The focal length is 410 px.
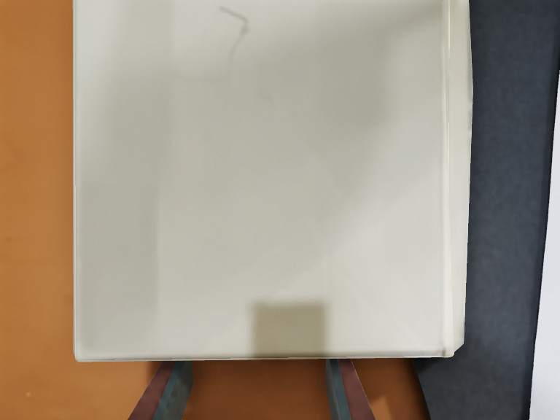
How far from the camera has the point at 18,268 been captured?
0.198 metres

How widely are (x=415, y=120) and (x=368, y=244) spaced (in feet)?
0.169

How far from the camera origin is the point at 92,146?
14.6 centimetres

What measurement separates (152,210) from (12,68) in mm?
122

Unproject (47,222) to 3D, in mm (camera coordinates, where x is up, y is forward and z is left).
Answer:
(-6, 198, 112)

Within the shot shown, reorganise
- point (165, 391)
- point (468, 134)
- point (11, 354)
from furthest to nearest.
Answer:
1. point (11, 354)
2. point (468, 134)
3. point (165, 391)

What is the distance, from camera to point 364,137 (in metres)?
0.155

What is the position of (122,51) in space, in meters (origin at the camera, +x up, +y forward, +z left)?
(0.057, 0.146, 0.056)

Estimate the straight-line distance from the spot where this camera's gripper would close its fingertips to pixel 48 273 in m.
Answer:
0.110

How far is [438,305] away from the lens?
157mm

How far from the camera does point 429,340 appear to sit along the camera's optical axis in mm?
156

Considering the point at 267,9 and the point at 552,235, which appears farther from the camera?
the point at 552,235

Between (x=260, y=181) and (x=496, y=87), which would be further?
(x=496, y=87)

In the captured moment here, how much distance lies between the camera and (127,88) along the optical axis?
0.480 ft

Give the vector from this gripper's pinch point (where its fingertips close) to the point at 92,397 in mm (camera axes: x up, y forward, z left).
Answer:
(-25, 17, 81)

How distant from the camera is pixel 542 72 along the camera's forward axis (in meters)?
0.183

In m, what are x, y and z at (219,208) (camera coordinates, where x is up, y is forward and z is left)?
(0.000, 0.149, 0.022)

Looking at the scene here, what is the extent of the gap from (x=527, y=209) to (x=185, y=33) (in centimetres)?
16.1

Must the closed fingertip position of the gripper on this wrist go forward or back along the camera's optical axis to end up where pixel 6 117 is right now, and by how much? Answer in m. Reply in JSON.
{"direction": "forward", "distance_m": 0.022}

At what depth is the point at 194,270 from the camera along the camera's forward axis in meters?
0.148

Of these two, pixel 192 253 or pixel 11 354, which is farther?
pixel 11 354

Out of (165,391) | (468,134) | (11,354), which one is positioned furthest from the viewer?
(11,354)

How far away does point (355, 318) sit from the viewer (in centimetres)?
15.4

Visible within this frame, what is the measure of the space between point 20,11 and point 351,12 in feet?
0.534

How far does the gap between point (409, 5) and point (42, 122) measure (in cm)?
17.5

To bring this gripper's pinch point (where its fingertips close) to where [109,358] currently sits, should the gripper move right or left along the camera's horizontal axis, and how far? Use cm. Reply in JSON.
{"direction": "left", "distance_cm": 5.2}

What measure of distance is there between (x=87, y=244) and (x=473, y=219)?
0.159 meters
